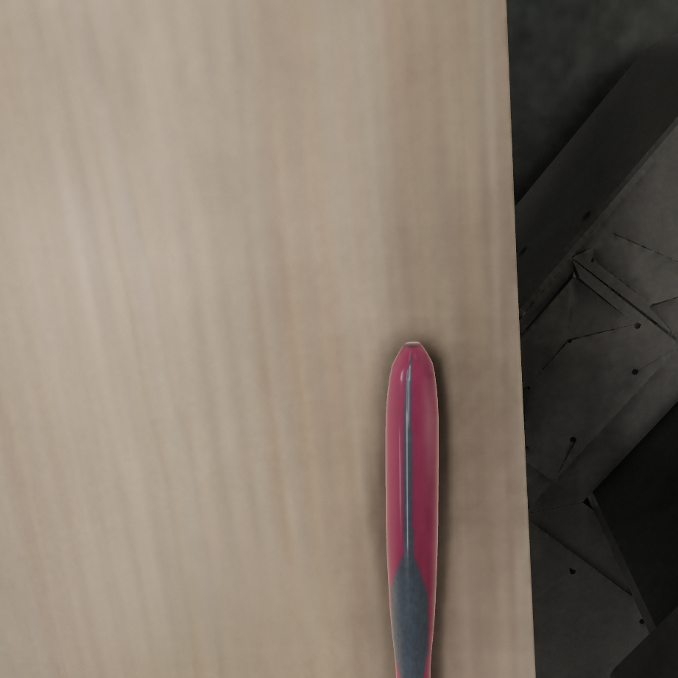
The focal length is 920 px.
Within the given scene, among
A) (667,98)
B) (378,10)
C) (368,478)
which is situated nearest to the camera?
(378,10)

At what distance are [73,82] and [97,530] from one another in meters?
0.089

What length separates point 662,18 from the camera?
0.741 meters

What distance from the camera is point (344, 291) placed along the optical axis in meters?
0.172

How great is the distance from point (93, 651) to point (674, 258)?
456mm

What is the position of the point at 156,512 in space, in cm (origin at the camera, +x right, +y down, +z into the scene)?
(-3.7, 3.5, 18.8)

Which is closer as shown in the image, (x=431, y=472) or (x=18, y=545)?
(x=431, y=472)

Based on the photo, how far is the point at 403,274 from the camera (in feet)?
0.558

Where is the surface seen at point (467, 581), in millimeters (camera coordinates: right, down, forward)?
(27, 50, 190)

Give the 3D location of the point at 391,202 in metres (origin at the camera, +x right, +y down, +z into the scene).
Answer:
(0.010, -0.025, 0.166)

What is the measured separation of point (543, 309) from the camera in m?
0.570

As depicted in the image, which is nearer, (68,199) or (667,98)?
(68,199)

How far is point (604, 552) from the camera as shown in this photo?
0.623 meters

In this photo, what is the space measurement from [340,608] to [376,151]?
95mm

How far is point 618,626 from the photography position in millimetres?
637

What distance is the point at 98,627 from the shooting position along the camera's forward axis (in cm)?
19.7

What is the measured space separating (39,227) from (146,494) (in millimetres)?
57

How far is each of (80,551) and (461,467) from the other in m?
0.081

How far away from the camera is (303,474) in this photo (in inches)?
7.23

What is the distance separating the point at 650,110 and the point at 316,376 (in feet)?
1.583

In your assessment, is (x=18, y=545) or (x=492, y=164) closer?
(x=492, y=164)

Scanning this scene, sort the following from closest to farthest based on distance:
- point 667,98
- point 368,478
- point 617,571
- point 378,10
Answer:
point 378,10
point 368,478
point 667,98
point 617,571

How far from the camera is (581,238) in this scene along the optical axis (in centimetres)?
55.4
